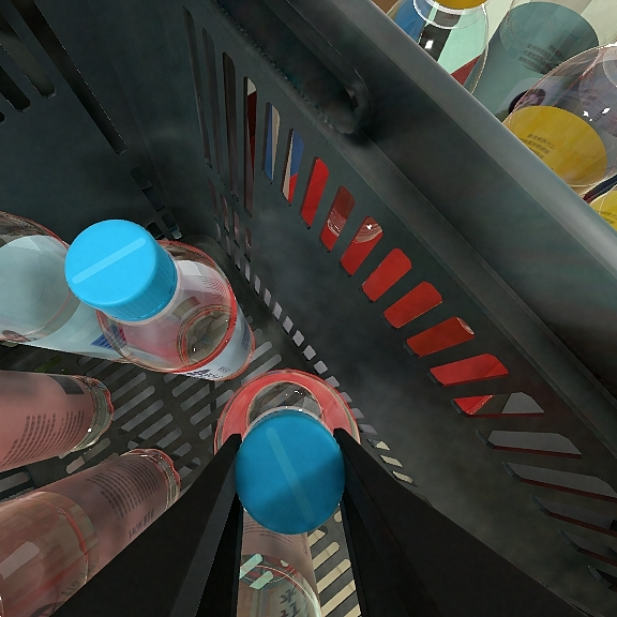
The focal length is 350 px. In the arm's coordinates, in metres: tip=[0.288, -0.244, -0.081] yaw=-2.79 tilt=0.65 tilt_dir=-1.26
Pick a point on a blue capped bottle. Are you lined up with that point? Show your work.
Blue capped bottle: at (206, 322)
Spot straight below the gripper: (286, 443)
Gap right in the picture: about -0.029 m
Gap up in the picture: about 0.046 m
Picture right, in the arm's axes = (cos(yaw), sin(yaw)) = (cos(-2.79), sin(-2.79)) = (-0.939, -0.344)
Picture up, in the arm's axes = (-sin(yaw), cos(yaw)) = (0.344, -0.939)
Move = gap right * picture right + gap up * picture up = -0.029 * (-0.939, -0.344) + 0.046 * (0.344, -0.939) = (0.043, -0.033) m
New position = tip + move = (0.288, -0.244) + (0.043, -0.033) = (0.331, -0.277) m
Distance to move = sqrt(0.043^2 + (-0.033)^2) = 0.054 m
Lined up (within 0.02 m)? 0.054 >= 0.02, so no
